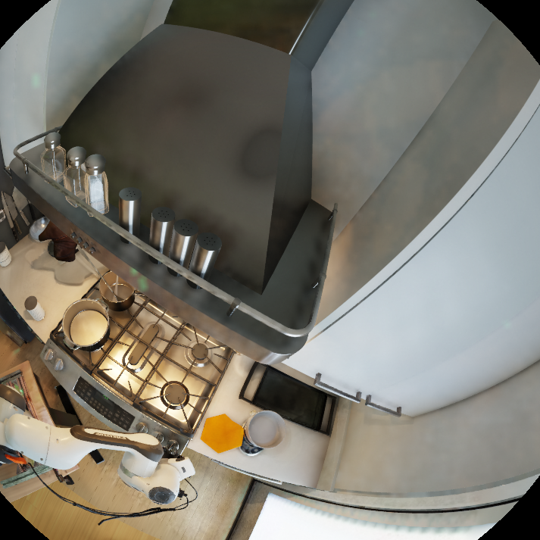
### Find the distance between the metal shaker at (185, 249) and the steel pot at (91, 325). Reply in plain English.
Estimated: 0.919 meters.

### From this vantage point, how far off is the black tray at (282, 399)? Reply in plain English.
Estimated at 1.037 meters.

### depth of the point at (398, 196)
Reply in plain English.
Maybe 0.411 meters.

